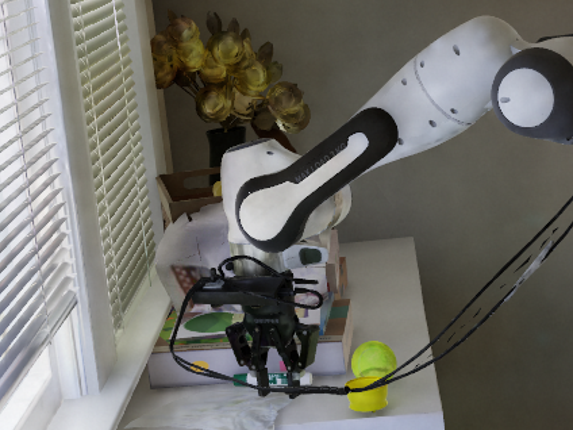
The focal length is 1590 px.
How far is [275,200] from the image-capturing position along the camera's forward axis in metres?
2.004

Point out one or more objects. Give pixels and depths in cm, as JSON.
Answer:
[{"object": "brown container", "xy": [188, 204], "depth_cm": 254.7}, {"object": "yellow flowers", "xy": [285, 110], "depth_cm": 294.3}, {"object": "white paper towel", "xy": [222, 418], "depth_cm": 216.9}]

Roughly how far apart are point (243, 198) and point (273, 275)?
172 millimetres

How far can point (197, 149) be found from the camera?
3176mm

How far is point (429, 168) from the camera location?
124.47 inches

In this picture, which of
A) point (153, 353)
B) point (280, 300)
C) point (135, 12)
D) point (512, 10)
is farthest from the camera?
point (512, 10)

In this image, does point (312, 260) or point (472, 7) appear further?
point (472, 7)

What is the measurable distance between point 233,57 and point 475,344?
79.9 cm

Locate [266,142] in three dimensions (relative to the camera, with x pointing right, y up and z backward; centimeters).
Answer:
(-2.6, 9.7, -213.1)

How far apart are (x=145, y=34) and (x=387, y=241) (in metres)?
0.676

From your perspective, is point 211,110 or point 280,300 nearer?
point 280,300

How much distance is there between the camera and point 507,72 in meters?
1.817

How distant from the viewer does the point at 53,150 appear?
2068 millimetres

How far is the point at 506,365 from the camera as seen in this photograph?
127.42 inches

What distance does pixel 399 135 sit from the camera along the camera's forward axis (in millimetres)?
1946

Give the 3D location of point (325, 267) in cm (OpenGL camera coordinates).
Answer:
(6.3, -8.5, -260.8)

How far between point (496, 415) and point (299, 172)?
4.636ft

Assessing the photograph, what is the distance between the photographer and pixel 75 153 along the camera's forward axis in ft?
6.931
